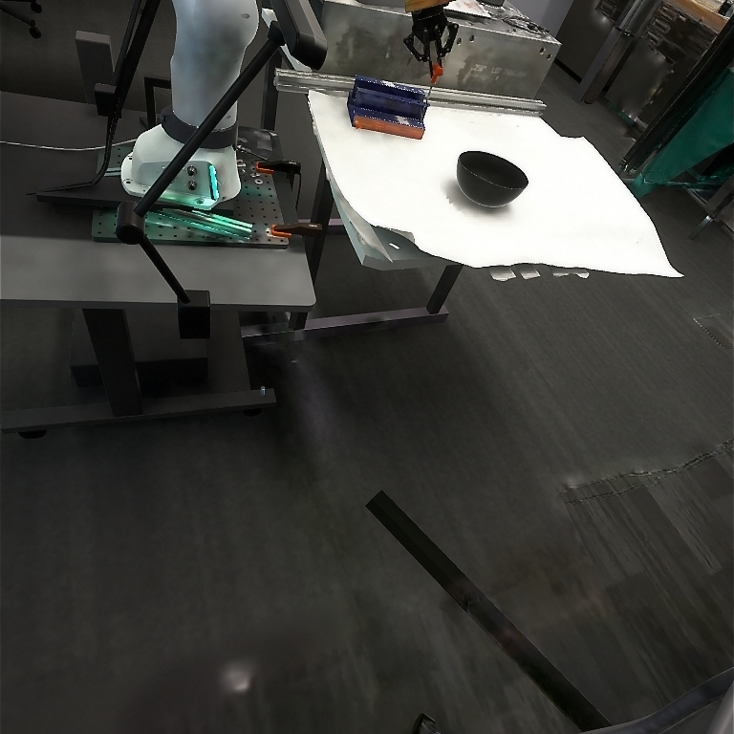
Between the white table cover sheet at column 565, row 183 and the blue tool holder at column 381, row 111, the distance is 1.8 ft.
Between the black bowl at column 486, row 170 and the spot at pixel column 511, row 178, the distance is 0.2 ft.
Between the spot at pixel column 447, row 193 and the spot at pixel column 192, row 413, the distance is 3.3 ft.
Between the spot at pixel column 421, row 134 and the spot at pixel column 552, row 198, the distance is 1.2 ft.
